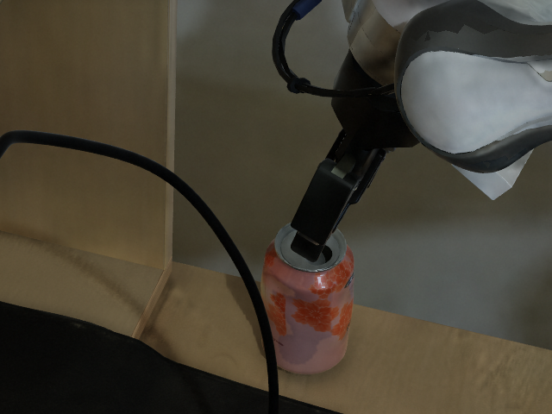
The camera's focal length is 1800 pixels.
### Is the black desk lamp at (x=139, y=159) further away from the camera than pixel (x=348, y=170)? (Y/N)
N

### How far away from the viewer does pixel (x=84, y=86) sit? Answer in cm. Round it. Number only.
134

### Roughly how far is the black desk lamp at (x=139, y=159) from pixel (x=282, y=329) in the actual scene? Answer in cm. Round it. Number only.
40

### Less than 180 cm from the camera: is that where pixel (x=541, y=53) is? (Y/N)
Y

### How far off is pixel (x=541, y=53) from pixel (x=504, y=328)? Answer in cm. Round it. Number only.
96

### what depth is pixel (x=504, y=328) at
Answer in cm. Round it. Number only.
189

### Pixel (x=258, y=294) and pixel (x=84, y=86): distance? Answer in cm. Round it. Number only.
31

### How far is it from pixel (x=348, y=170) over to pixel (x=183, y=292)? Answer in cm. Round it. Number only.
30

